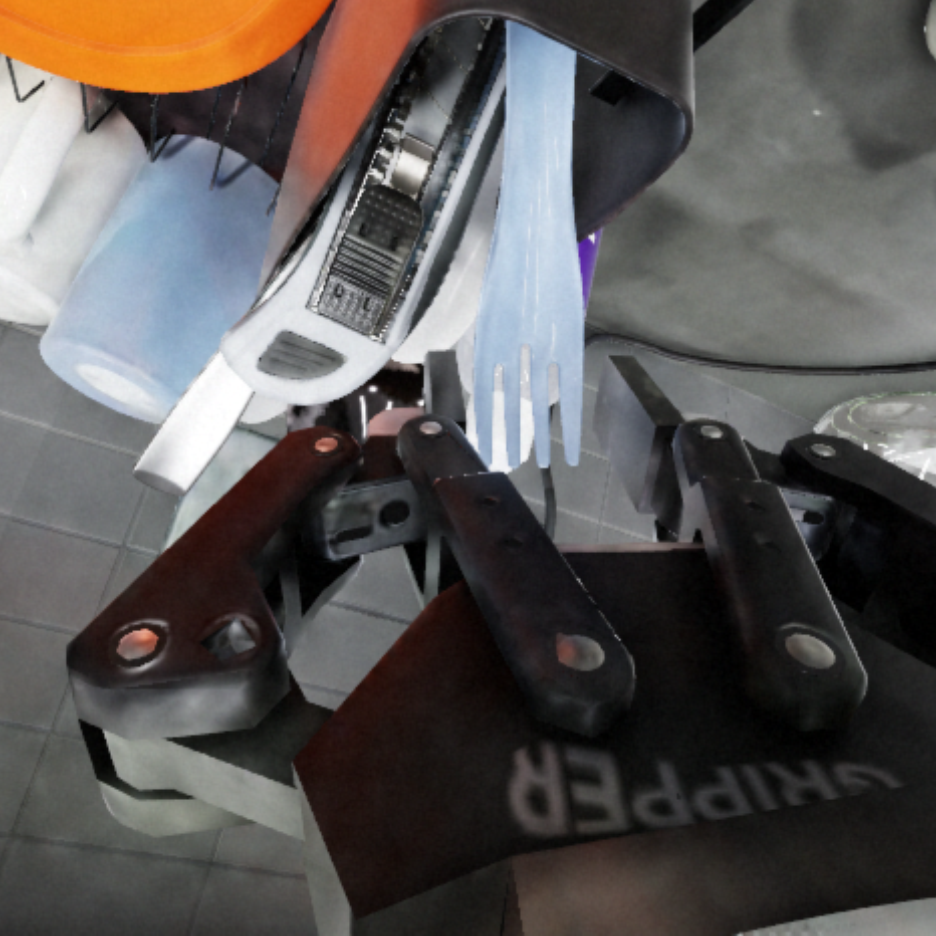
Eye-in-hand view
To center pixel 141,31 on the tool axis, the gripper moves 4.5 in left and 3.1 in up.
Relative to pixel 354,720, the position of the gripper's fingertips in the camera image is higher.
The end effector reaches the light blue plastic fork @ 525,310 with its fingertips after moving 0.0 in right, 0.7 in up and 0.3 in forward.
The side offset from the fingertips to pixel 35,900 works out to 8.5 in left.
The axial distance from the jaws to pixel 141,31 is 4.2 in.
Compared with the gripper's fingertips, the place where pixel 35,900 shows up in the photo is lower.
